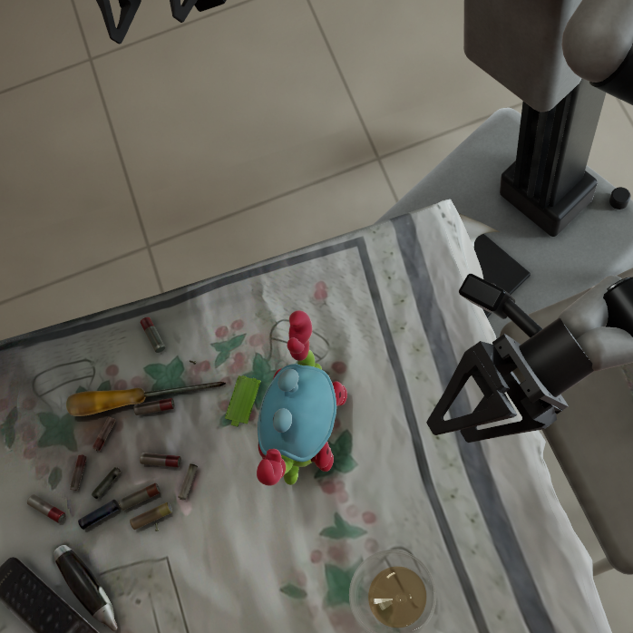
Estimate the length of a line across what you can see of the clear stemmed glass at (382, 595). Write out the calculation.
Physical size: about 8.7 cm
Opposite edges: (349, 595), (436, 595)
Apparent size = 436 - 349 = 87 px
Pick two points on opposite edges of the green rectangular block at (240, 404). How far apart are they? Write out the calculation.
Physical size: about 6.3 cm
Opposite edges: (234, 426), (249, 378)
Apparent size = sqrt((249 - 234)^2 + (426 - 378)^2) = 50 px
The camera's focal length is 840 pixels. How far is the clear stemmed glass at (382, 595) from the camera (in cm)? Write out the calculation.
Distance from the camera = focal length * physical size / apparent size = 840 * 8.7 / 87 = 84.0 cm
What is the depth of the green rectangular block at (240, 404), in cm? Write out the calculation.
Distance from the camera = focal length * physical size / apparent size = 840 * 6.3 / 50 = 105.8 cm
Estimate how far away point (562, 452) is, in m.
1.36
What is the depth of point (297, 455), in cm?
95.3
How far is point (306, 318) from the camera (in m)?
0.95
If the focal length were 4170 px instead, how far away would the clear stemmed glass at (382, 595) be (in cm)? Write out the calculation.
Distance from the camera = focal length * physical size / apparent size = 4170 * 8.7 / 87 = 417.0 cm
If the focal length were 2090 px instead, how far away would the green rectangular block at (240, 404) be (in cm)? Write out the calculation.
Distance from the camera = focal length * physical size / apparent size = 2090 * 6.3 / 50 = 263.3 cm
